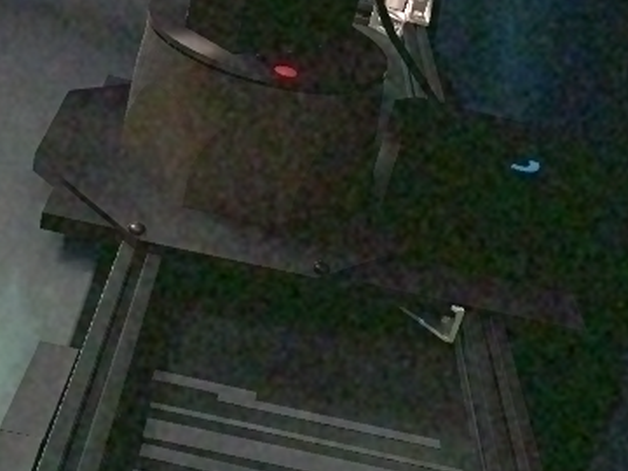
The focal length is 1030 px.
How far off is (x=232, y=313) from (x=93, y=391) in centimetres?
11.0

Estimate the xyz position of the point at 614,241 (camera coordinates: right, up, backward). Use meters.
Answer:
(0.182, -0.004, -0.623)

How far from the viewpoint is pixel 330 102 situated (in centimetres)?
49.3

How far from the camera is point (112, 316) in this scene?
1.401 ft

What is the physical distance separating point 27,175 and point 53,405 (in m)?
0.189

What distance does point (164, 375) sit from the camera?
1.415ft

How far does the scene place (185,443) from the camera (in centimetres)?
39.7

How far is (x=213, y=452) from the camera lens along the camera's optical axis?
398 mm

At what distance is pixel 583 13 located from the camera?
64.3cm

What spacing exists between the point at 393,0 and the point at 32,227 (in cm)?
52.5

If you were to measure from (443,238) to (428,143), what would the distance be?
4.9 cm

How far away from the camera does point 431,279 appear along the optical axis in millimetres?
517

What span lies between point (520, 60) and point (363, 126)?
268 mm

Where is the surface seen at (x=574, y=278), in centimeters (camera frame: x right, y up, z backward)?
(13.9, -2.3, -54.7)

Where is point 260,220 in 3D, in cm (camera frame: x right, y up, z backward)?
(-2.6, 0.7, -51.3)

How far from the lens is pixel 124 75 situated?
704 mm

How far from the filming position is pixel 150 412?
410mm
